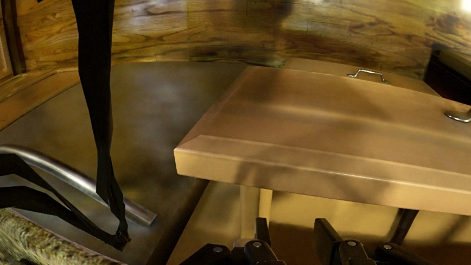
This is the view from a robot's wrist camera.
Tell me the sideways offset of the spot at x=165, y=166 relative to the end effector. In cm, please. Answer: From here, 14.3 centimeters to the left.
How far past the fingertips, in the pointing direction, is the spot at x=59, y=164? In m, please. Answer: Approx. 0.105 meters.
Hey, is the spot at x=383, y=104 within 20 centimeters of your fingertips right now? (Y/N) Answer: Y
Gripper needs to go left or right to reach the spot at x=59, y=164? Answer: Left, no doubt.
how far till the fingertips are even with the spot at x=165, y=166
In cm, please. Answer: Looks like 19.4 centimeters.
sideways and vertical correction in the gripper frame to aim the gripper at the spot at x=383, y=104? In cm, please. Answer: Move 6.9 centimeters to the right and 8.5 centimeters up.
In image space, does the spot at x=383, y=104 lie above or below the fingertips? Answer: The spot at x=383, y=104 appears above the fingertips in the picture.
